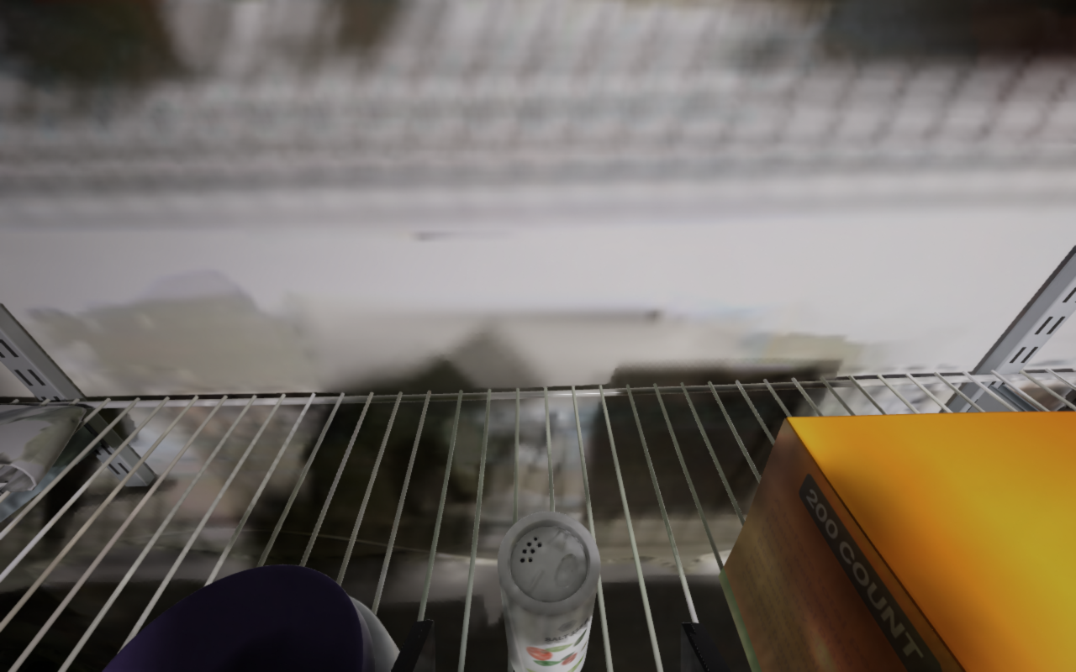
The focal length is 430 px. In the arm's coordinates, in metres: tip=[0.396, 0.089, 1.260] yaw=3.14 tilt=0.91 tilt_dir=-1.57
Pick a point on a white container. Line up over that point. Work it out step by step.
White container: pixel (555, 594)
Going straight down, the gripper lands: below the picture
Gap right in the picture ≈ 0.001 m
Gap up in the picture ≈ 0.015 m
Picture right, in the arm's axes = (cos(yaw), sin(yaw)) = (cos(3.14), sin(3.14)) = (-1.000, 0.002)
Picture up, in the arm's axes = (-sin(yaw), cos(yaw)) = (-0.002, -1.000)
Move = gap right × picture right + gap up × picture up = 0.001 × (-1.000, 0.002) + 0.015 × (-0.002, -1.000) = (-0.001, -0.015) m
New position = tip + move = (0.396, 0.089) + (-0.001, -0.015) = (0.395, 0.074) m
Length of the move = √((-0.001)² + (-0.015)²) = 0.015 m
Lined up already (within 0.02 m)? 0.015 < 0.02, so yes
